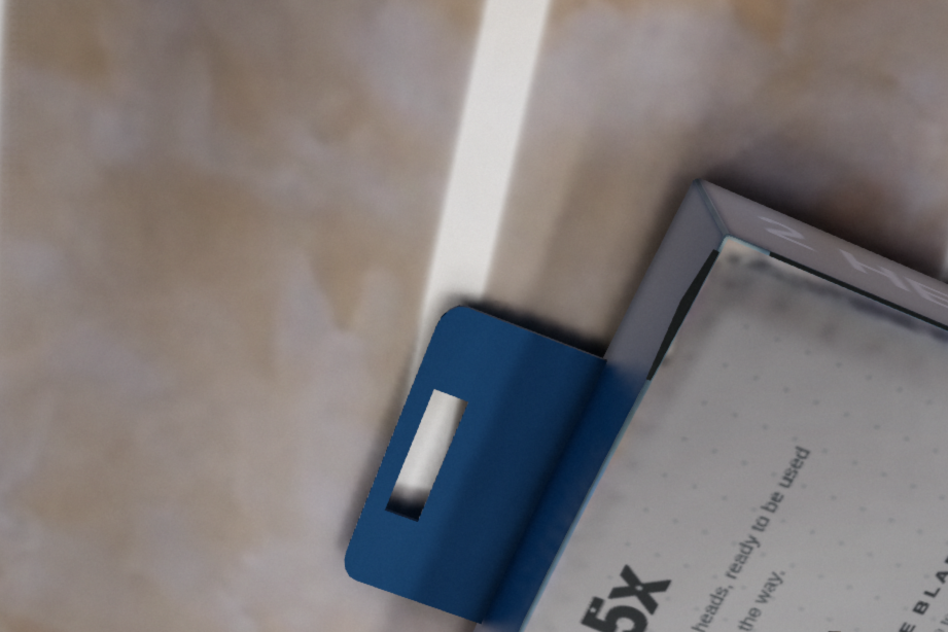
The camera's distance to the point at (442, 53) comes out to 18.9 centimetres.
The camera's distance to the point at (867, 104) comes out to 19.1 centimetres.
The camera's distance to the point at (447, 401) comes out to 21.3 centimetres.
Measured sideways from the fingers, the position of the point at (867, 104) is 5.7 centimetres to the right.
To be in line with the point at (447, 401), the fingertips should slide 0.6 centimetres to the left.
